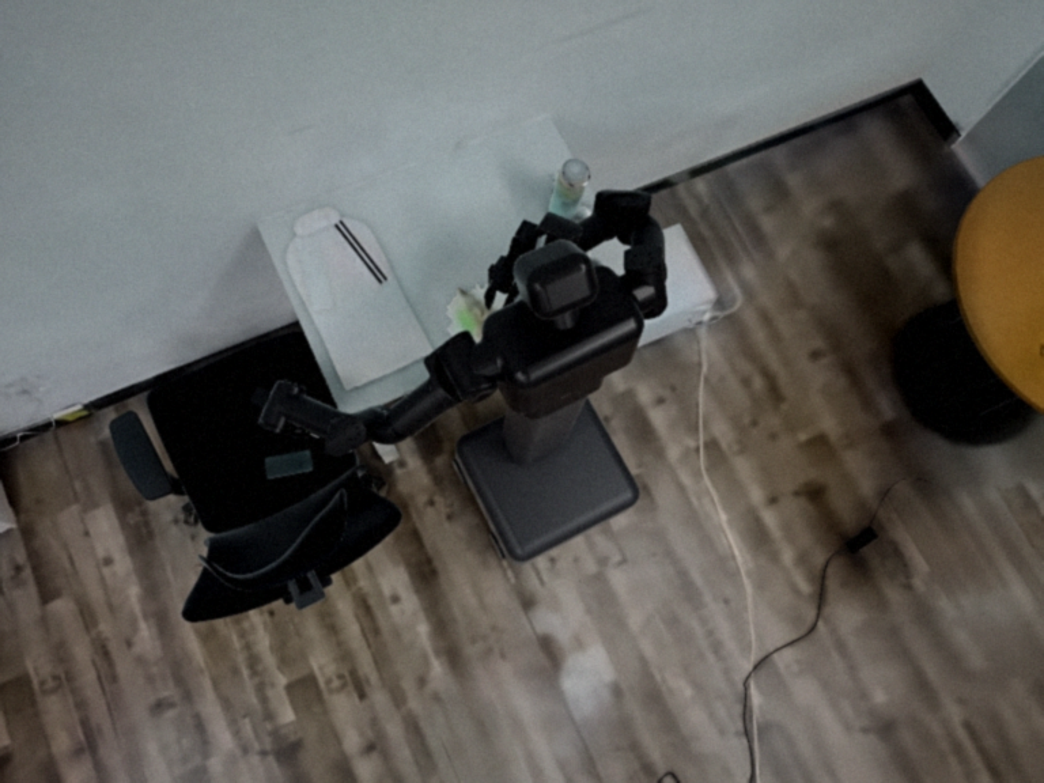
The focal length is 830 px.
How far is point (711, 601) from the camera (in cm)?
280.3
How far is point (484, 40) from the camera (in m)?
2.020
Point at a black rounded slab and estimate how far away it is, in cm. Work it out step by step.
Position in the image: (295, 461)
Endpoints: (265, 468), (312, 459)
Size in pixels = sqrt((312 - 265)**2 + (468 - 459)**2) = 48 px
Actual size ~ 13.3 cm
Depth = focal length * actual size / size in pixels = 830 * 13.3 / 48 = 230.0 cm
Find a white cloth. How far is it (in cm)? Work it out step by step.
Position in the image: (332, 254)
Endpoints: (310, 311), (392, 271)
Size in pixels = sqrt((392 - 310)**2 + (311 - 271)**2) = 91 px
Actual size ~ 24.4 cm
Depth = focal length * actual size / size in pixels = 830 * 24.4 / 91 = 222.5 cm
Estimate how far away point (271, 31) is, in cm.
169.8
